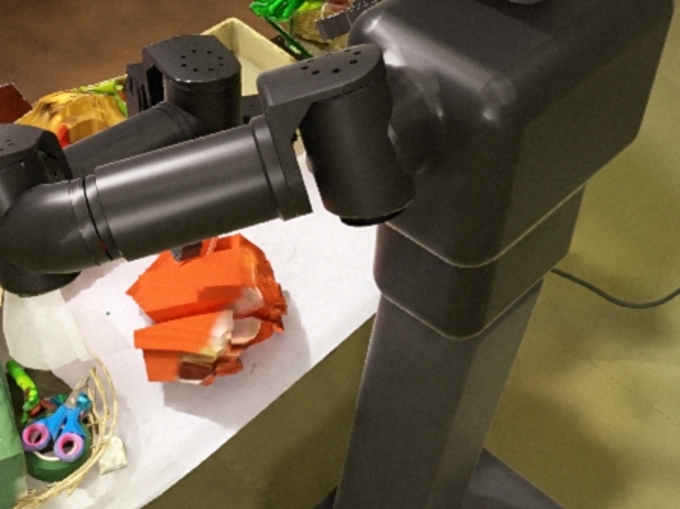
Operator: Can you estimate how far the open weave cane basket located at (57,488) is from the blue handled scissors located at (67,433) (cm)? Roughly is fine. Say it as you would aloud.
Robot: Eight centimetres.
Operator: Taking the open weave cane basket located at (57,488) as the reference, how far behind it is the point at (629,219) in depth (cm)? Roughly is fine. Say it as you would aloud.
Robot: One hundred thirty-five centimetres.
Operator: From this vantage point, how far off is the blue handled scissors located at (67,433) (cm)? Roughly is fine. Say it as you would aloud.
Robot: One hundred forty-seven centimetres.
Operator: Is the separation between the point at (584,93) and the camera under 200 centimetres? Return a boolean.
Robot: True
